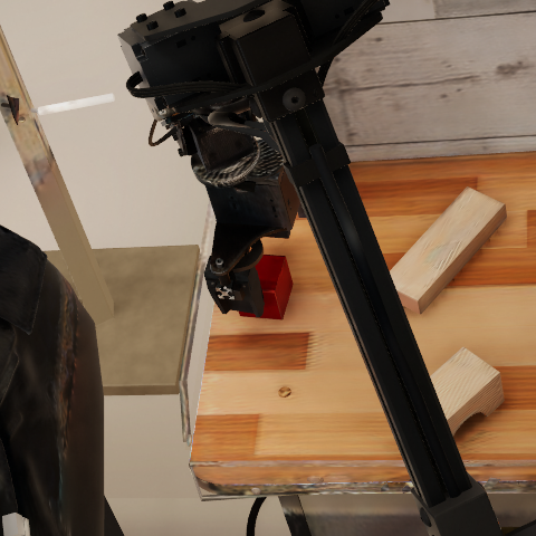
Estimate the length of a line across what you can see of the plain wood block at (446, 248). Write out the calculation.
Actual span ≈ 3.2 cm
Opposite edges: (426, 230), (465, 264)
Span in the image = √((465 - 426)² + (264 - 230)²) = 52 px
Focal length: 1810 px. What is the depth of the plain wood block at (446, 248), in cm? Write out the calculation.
Distance = focal length × actual span / span in the image = 1810 × 3.2 / 52 = 111.4 cm
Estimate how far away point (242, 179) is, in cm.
102.6
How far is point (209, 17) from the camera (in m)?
0.677
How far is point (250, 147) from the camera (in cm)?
102.4
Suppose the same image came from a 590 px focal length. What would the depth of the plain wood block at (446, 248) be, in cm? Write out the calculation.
Distance = focal length × actual span / span in the image = 590 × 3.2 / 52 = 36.3 cm
